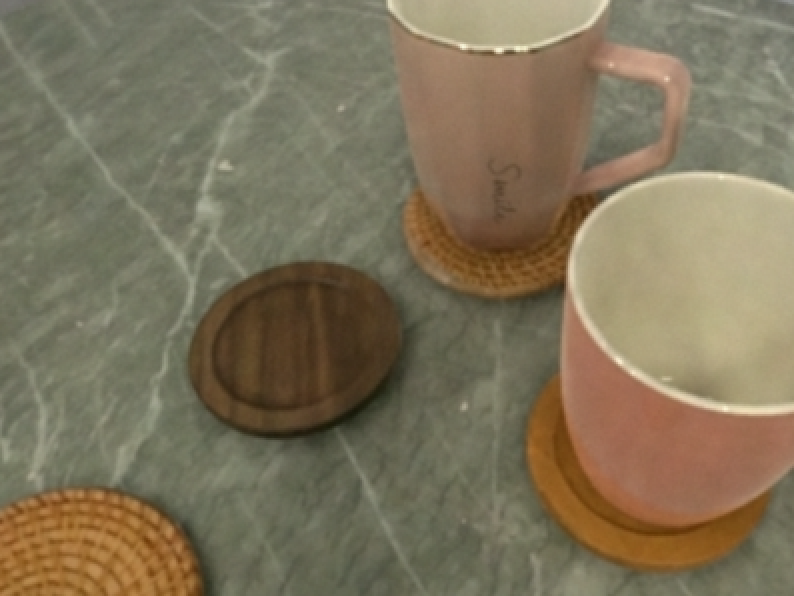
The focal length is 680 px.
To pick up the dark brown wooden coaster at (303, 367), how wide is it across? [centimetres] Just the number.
8.9
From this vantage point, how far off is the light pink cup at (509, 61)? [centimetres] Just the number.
23.0
